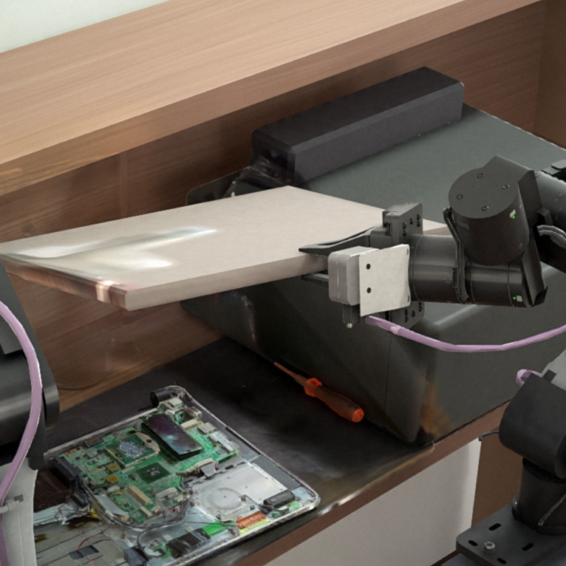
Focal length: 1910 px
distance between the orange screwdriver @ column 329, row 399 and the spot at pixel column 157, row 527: 1.0 feet
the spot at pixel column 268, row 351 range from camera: 6.9 feet
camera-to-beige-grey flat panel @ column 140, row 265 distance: 5.3 feet
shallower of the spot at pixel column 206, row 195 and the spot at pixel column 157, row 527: The spot at pixel column 157, row 527
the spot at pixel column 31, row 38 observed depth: 6.5 feet
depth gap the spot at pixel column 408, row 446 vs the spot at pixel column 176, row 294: 1.3 feet
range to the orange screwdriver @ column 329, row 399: 6.6 feet
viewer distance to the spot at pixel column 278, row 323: 6.8 feet
